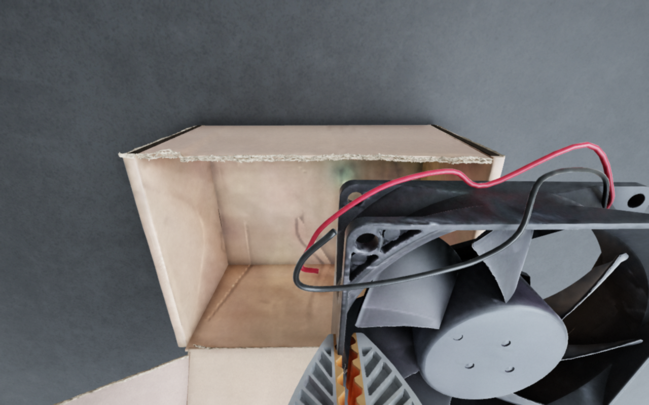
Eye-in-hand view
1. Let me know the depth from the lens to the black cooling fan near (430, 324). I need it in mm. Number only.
77
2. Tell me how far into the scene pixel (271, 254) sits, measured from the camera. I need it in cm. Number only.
24.7
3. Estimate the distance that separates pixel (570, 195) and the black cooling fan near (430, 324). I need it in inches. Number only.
2.0
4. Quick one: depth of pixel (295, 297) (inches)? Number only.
8.5
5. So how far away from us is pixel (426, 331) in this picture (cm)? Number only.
8.1
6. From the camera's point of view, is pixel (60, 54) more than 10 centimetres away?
yes
